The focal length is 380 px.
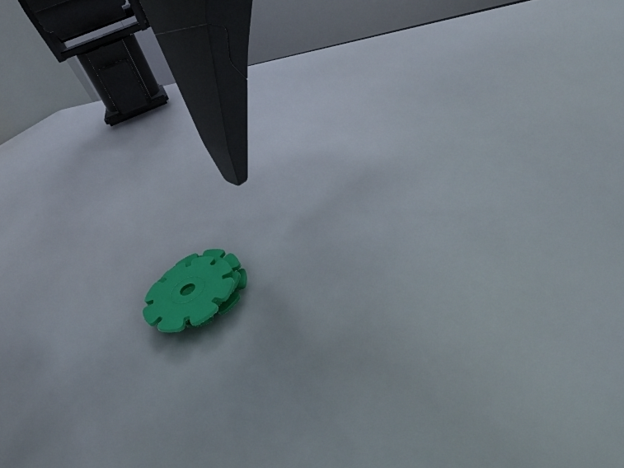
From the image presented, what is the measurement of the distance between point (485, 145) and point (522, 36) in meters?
0.139

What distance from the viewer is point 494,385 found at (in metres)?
0.090

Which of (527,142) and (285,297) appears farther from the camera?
(527,142)

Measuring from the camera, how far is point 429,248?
0.128 meters

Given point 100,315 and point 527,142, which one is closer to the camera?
point 100,315

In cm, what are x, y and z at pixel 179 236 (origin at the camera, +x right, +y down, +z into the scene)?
(-6.1, 0.1, 17.0)

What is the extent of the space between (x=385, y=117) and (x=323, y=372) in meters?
0.155

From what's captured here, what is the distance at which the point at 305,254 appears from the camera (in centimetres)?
14.0

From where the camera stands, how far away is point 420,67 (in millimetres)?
259

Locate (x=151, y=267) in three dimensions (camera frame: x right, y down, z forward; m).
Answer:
(-0.069, 0.014, 0.156)

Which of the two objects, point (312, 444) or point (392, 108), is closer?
point (312, 444)

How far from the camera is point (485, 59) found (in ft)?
0.790

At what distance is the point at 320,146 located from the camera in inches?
8.10

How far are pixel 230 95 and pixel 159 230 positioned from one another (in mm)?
93

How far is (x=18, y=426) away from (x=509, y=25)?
350 millimetres

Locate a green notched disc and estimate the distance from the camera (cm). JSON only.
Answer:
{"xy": [179, 281], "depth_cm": 13.2}

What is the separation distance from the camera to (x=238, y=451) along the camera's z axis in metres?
0.090

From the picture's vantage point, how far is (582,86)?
18.6 centimetres
